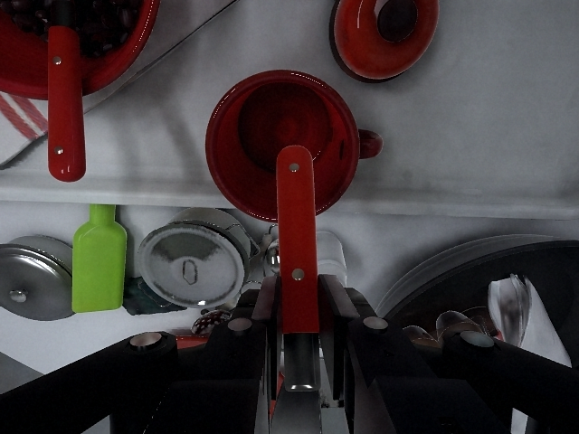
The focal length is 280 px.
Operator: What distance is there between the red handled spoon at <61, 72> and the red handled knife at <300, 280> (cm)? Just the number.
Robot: 17.3
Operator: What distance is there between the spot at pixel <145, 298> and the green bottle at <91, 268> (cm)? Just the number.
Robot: 6.8
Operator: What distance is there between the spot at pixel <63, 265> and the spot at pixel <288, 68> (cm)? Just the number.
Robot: 27.8
